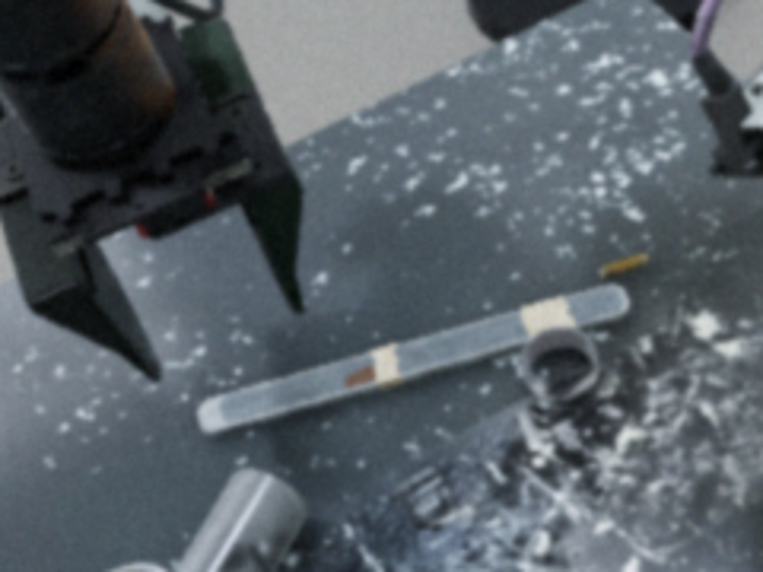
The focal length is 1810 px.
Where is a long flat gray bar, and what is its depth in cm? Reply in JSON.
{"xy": [233, 417], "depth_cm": 80.5}
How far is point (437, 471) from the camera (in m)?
0.773
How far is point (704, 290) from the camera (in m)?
0.823
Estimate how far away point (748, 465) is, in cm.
75.8
